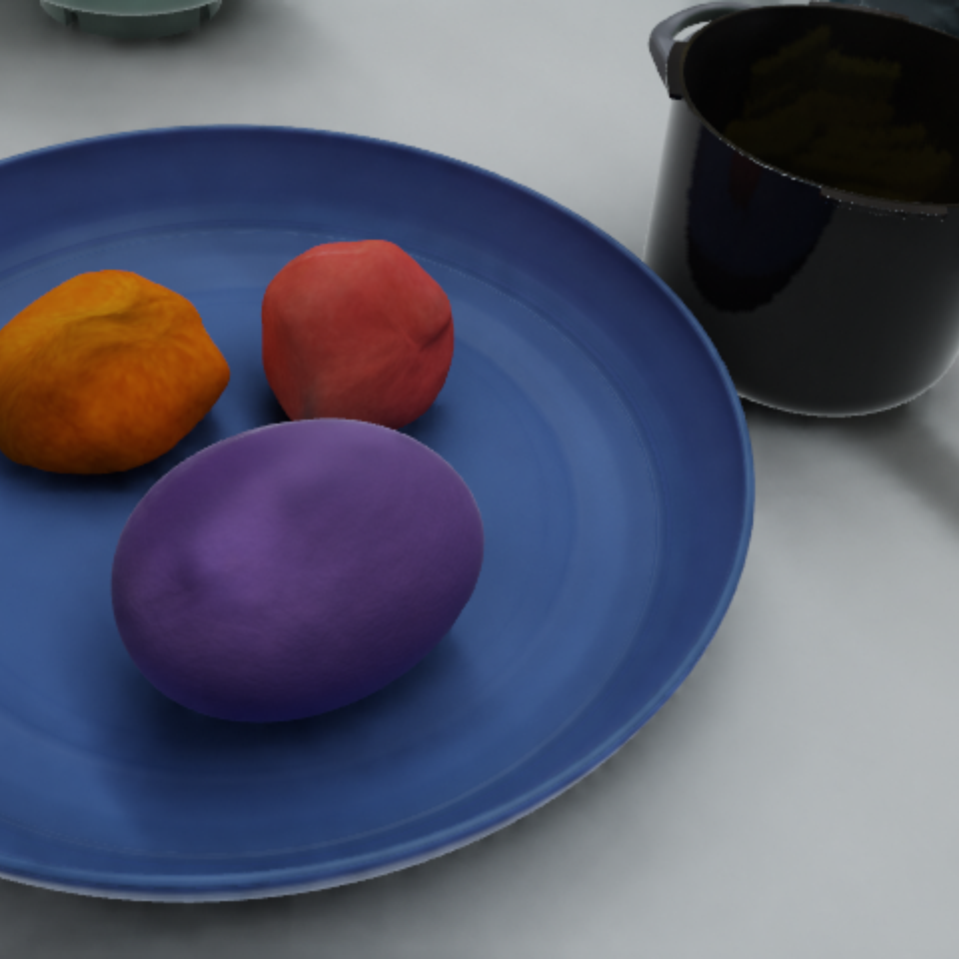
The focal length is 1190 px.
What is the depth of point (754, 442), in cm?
35.8
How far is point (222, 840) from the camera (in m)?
0.243
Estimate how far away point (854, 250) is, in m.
0.314
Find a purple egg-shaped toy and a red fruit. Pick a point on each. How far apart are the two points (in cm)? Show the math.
Purple egg-shaped toy: pixel (330, 598), depth ≈ 23.0 cm
Red fruit: pixel (338, 332), depth ≈ 30.0 cm
Difference across the image ≈ 6.1 cm
Depth difference = 30.0 - 23.0 = 7.0 cm
Total distance = √(difference across the image² + depth difference²) = √(6.1² + 7.0²) = 9.3 cm
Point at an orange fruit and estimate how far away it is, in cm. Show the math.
Location: (74, 400)
Opposite edges: (48, 292), (146, 463)
Apparent span = √((146 - 48)² + (463 - 292)²) = 197 px
Physical span ≈ 5.0 cm
Distance from the camera = focal length · physical span / apparent span = 1190 · 5.0 / 197 = 30.2 cm
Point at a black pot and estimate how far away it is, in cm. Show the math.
Location: (868, 122)
Opposite edges: (901, 14), (901, 403)
Apparent span = 403 - 14 = 389 px
Physical span ≈ 12.6 cm
Distance from the camera = focal length · physical span / apparent span = 1190 · 12.6 / 389 = 38.5 cm
